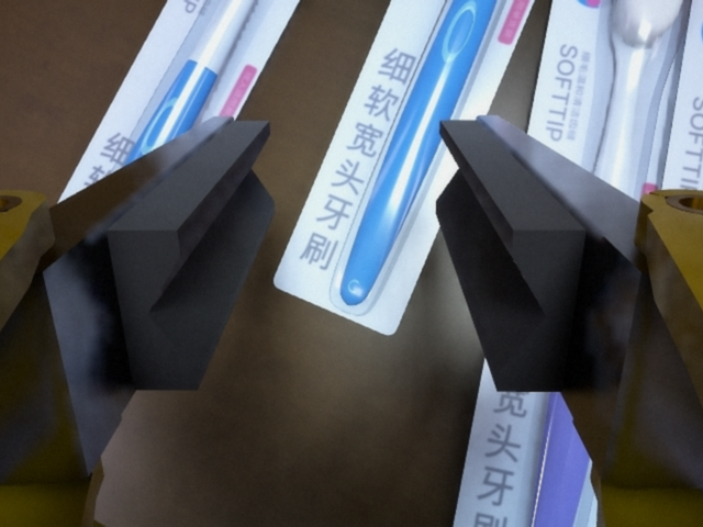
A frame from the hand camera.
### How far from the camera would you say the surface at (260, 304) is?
about 189 mm

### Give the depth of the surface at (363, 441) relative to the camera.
about 181 mm

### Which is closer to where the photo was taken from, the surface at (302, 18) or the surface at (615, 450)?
the surface at (615, 450)

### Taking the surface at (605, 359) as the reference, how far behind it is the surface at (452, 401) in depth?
about 121 mm

